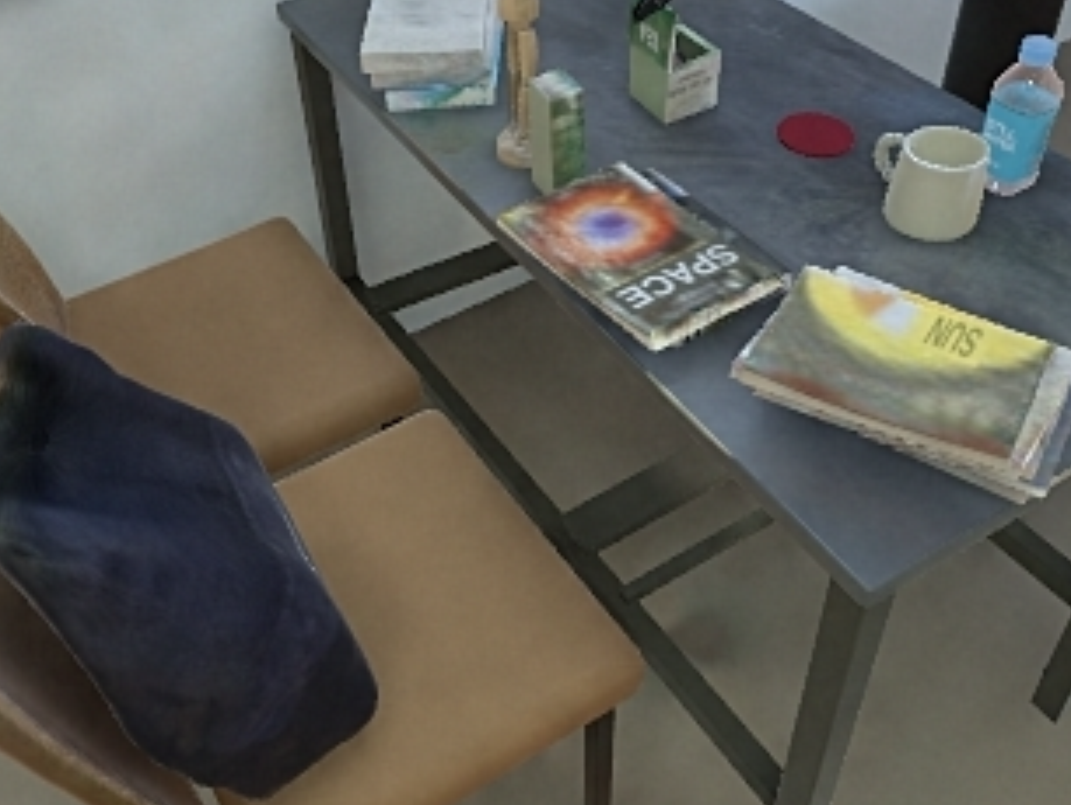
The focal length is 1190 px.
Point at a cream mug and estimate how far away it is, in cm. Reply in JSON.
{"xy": [939, 201], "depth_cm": 118.1}
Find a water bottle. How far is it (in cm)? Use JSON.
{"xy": [1016, 162], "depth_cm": 122.9}
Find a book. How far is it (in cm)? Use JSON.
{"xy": [607, 225], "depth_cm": 119.7}
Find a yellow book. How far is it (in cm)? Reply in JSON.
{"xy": [883, 383], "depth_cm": 92.2}
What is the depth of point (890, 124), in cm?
137.8
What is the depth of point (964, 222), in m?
1.20
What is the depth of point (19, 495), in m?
0.92
